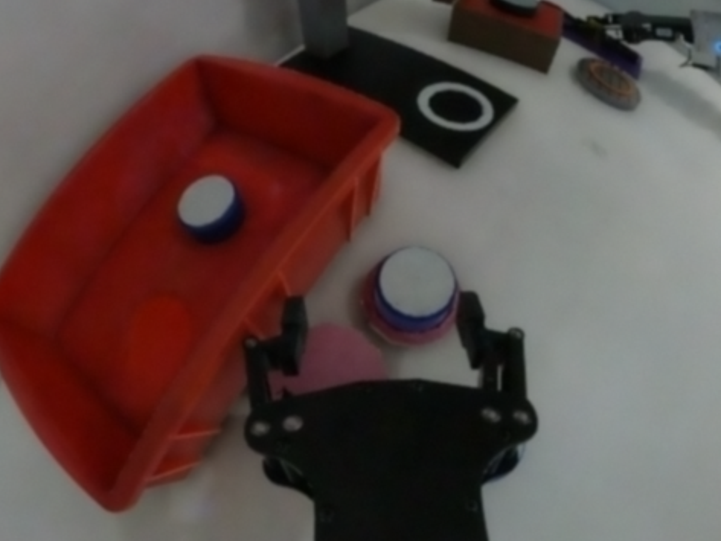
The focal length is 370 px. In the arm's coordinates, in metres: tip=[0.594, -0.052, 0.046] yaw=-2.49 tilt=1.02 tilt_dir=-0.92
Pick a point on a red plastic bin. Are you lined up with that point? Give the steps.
Red plastic bin: pixel (84, 311)
Spot straight below the gripper: (380, 340)
Offset right in the image ≈ -0.215 m
Offset up in the image ≈ 0.022 m
Image right, in the arm's axes = (cos(yaw), sin(yaw)) = (cos(-2.49), sin(-2.49)) = (-0.795, -0.606)
Image up, in the arm's axes = (-sin(yaw), cos(yaw)) = (0.606, -0.795)
Move = offset right * image right + offset up * image up = -0.215 * (-0.795, -0.606) + 0.022 * (0.606, -0.795) = (0.184, 0.113) m
Goal = tip + move = (0.594, -0.052) + (0.184, 0.113) = (0.778, 0.061) m
Length of the move = sqrt(0.184^2 + 0.113^2) = 0.216 m
Lined up (within 0.02 m)? 0.216 >= 0.02, so no
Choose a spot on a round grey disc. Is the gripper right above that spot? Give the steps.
Round grey disc: pixel (602, 89)
Spot straight below the gripper: (380, 340)
Offset right in the image ≈ 0.240 m
Offset up in the image ≈ 0.249 m
Image right, in the arm's axes = (cos(yaw), sin(yaw)) = (cos(-2.49), sin(-2.49)) = (-0.795, -0.606)
Image up, in the arm's axes = (-sin(yaw), cos(yaw)) = (0.606, -0.795)
Move = offset right * image right + offset up * image up = 0.240 * (-0.795, -0.606) + 0.249 * (0.606, -0.795) = (-0.040, -0.343) m
Goal = tip + move = (0.594, -0.052) + (-0.040, -0.343) = (0.554, -0.395) m
Length of the move = sqrt((-0.040)^2 + (-0.343)^2) = 0.345 m
Lined up (within 0.02 m)? 0.345 >= 0.02, so no
